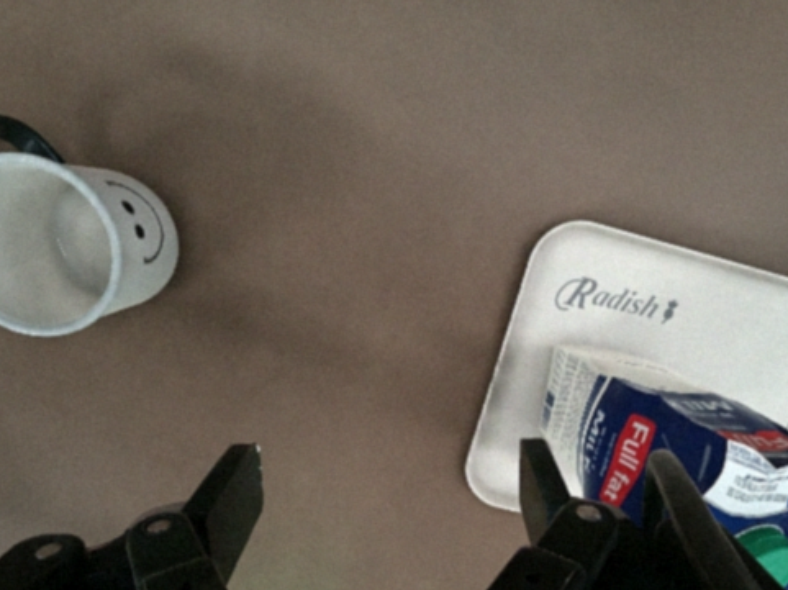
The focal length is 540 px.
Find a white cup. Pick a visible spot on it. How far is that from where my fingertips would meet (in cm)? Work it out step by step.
Where the fingertips would meet: at (397, 461), depth ≈ 16.7 cm
White cup: at (23, 230), depth ≈ 33.7 cm
Ahead = object depth − fingertip depth = 33.7 − 16.7 = 17.0 cm
Right of the fingertips ≈ -24.4 cm
Down from the fingertips ≈ -11.0 cm
Total distance = √(ahead² + right² + down²) = √(17.0² + (-24.4)² + (-11.0)²) = 31.7 cm
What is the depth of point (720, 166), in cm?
36.5
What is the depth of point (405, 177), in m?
0.363
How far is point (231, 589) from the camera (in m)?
0.447
